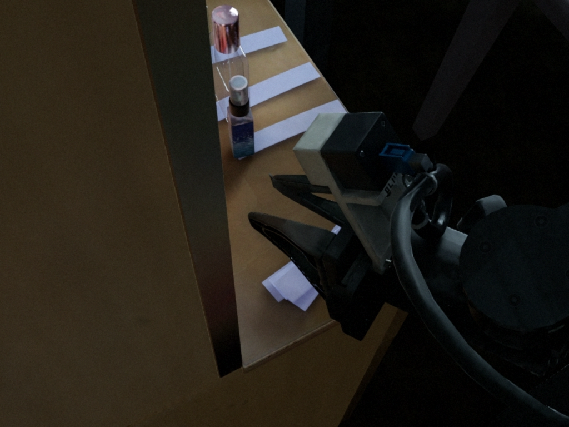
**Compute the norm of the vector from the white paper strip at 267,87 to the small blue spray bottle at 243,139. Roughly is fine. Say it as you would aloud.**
Eight centimetres

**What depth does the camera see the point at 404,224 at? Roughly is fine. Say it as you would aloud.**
Thirty-one centimetres

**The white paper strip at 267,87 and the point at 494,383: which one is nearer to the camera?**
The point at 494,383

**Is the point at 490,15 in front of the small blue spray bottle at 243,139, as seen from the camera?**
No

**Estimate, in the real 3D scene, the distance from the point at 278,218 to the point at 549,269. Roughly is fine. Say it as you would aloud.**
Eighteen centimetres

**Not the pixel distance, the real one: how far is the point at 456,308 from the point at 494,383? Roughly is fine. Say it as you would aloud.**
Eleven centimetres

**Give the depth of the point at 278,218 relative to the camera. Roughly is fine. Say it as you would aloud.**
Forty-four centimetres

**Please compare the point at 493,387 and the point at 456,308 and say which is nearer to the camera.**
The point at 493,387

